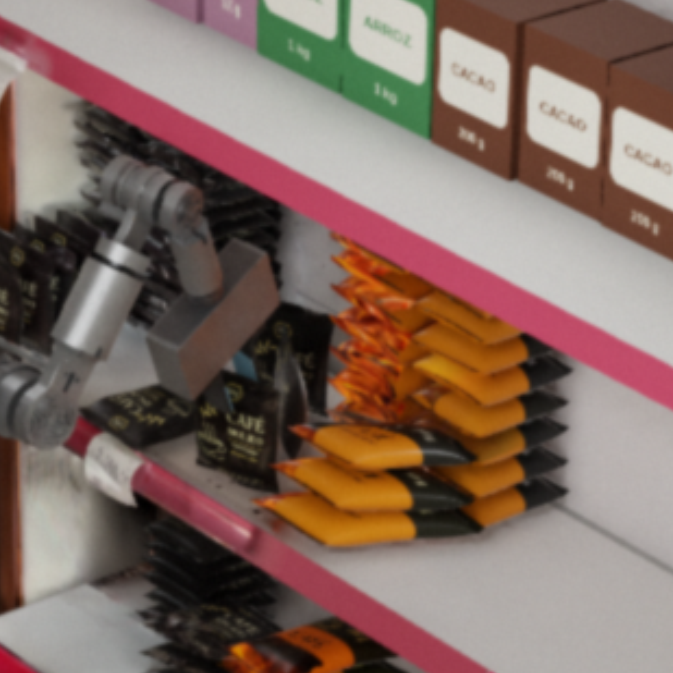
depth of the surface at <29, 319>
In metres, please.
I'd estimate 4.72 meters.
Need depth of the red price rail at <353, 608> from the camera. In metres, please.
4.27 meters or so.
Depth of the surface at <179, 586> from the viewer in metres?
Its depth is about 4.90 meters.
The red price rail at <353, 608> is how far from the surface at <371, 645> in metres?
Somewhere around 0.26 meters.
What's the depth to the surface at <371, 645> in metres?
It's roughly 4.52 meters from the lens.
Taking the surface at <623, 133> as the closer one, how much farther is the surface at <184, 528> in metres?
About 0.88 meters.
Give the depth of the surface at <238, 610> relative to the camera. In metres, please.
Maybe 4.81 meters.
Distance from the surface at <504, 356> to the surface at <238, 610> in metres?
About 0.64 meters apart.
